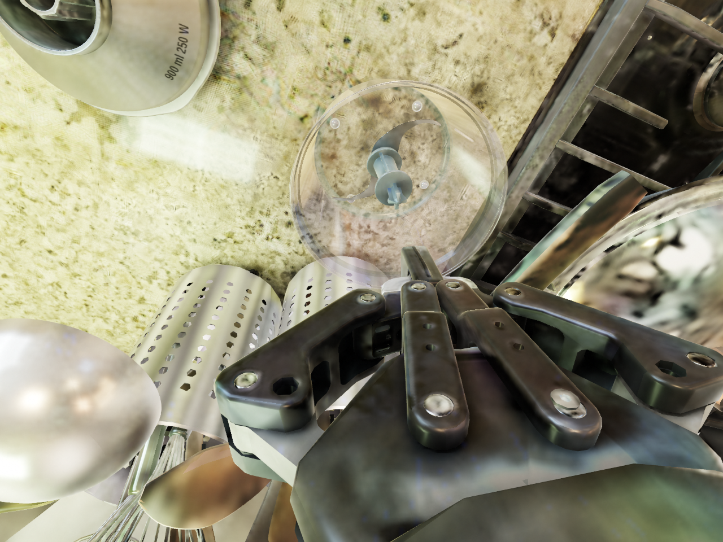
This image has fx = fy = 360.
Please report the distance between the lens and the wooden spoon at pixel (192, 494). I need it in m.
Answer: 0.182 m
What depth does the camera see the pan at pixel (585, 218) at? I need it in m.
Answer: 0.214 m
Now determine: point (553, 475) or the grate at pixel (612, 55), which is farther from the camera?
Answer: the grate at pixel (612, 55)
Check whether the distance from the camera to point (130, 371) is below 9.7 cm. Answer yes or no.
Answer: no
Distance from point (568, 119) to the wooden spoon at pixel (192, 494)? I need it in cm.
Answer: 35.9 cm
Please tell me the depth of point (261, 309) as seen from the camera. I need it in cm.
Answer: 38.5 cm
